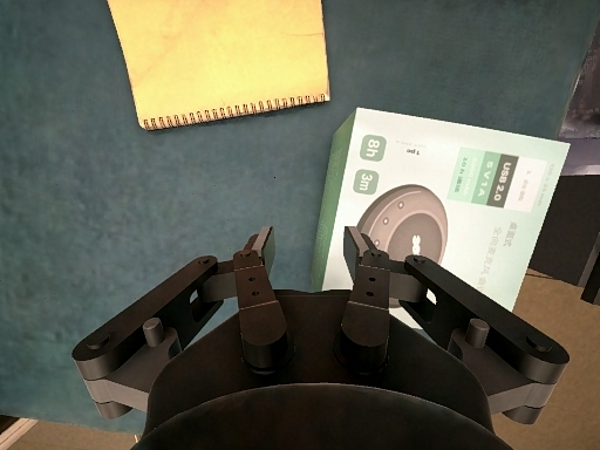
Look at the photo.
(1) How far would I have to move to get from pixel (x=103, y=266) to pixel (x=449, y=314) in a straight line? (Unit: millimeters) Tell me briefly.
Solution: As the crow flies, pixel (x=103, y=266) to pixel (x=449, y=314) is 365 millimeters.
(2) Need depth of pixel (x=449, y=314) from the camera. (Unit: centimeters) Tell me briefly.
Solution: In this image, the depth of pixel (x=449, y=314) is roughly 8.6 centimeters.
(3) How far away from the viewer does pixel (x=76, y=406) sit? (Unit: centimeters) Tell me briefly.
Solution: The depth of pixel (x=76, y=406) is 33.2 centimeters.
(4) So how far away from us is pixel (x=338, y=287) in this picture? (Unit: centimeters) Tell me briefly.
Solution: In camera coordinates, pixel (x=338, y=287) has a depth of 19.5 centimeters.
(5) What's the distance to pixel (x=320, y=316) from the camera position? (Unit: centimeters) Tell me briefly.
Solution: From where the picture was taken, pixel (x=320, y=316) is about 7.7 centimeters away.
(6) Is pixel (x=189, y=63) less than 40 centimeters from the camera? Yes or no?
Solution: yes
